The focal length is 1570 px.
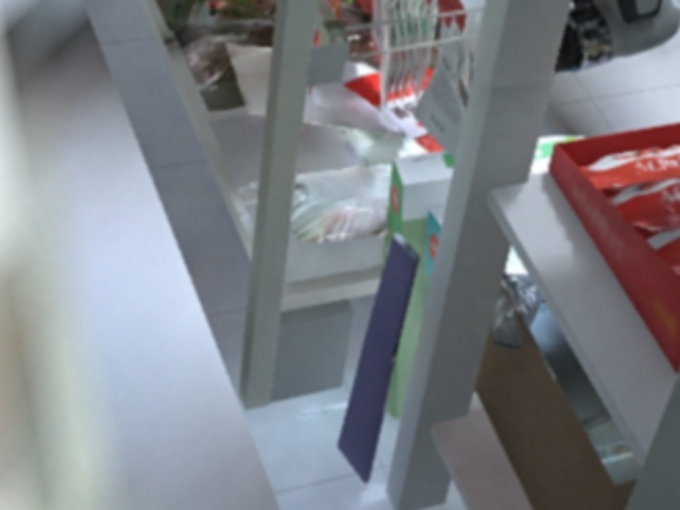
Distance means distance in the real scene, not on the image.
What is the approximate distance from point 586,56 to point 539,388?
0.65m

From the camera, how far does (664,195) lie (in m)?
1.49

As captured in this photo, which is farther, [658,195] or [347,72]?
[347,72]

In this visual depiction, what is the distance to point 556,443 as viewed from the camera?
1.65 metres

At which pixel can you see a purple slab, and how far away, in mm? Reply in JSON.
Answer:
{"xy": [402, 271], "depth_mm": 1626}

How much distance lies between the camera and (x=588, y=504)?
5.246 feet

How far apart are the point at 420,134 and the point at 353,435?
390 mm

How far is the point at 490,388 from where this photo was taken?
5.922 feet

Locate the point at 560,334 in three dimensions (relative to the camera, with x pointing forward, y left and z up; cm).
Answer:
(176.6, -24.9, -9.0)

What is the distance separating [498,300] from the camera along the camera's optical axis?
1.72m

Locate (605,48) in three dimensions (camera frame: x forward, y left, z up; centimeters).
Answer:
(215.8, -36.9, 28.8)

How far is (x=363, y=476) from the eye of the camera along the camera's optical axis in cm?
197.2

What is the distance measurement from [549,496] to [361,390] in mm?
280

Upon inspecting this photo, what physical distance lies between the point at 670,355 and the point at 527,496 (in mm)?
394

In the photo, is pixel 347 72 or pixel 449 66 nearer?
pixel 449 66

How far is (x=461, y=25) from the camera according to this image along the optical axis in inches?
87.89

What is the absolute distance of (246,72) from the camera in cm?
202.2

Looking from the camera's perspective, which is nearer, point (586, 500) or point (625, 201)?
point (625, 201)
